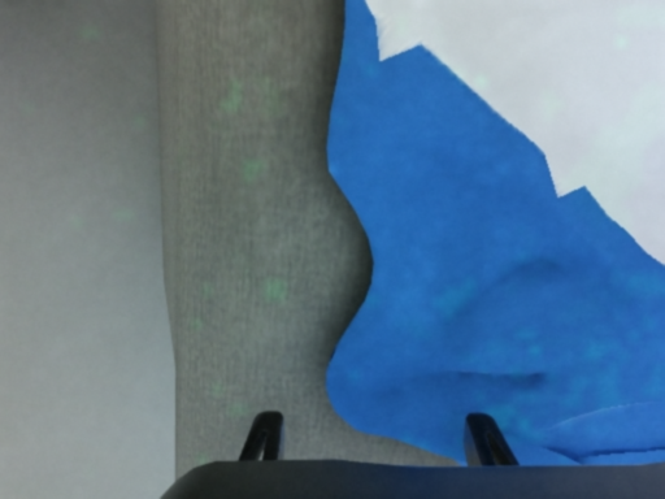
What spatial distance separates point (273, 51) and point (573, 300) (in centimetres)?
8.7

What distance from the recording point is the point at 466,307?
14.2 centimetres

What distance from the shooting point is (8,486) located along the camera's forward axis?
54.9 centimetres

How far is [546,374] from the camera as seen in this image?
15.5cm

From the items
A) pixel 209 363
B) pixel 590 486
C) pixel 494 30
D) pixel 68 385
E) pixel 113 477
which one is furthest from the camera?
pixel 113 477

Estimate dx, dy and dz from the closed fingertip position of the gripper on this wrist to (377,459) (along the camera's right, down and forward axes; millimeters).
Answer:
(3, 22, 40)

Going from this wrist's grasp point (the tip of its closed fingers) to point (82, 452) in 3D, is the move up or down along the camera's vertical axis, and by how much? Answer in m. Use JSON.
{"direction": "down", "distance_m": 0.147}

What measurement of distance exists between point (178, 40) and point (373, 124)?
0.05 metres

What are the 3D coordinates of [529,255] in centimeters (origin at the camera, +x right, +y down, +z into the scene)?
(4.4, 0.1, 13.8)

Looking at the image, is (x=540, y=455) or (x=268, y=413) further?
(x=540, y=455)

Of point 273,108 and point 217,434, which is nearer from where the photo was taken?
point 273,108

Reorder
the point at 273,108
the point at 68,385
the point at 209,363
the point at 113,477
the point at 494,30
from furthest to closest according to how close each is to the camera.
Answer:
1. the point at 113,477
2. the point at 68,385
3. the point at 209,363
4. the point at 273,108
5. the point at 494,30

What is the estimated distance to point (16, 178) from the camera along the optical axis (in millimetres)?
426

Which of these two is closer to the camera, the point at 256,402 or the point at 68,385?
the point at 256,402

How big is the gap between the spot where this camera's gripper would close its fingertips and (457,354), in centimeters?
2.7

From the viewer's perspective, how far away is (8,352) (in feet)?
1.60

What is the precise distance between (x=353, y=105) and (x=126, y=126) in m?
0.36

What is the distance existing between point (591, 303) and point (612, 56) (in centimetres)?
5.7

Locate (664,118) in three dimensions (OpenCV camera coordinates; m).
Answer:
(0.066, -0.026, 0.122)

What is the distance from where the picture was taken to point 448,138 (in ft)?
0.38

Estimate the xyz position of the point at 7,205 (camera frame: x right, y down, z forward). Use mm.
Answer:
(-229, -31, 433)

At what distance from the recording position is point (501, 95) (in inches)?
4.39

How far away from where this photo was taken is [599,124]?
0.12 metres

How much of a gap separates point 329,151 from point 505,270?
0.05 m

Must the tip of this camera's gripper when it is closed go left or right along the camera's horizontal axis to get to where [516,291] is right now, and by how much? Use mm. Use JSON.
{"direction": "right", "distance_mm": 32}

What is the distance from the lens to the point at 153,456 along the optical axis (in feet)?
1.92

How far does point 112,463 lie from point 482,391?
51.0cm
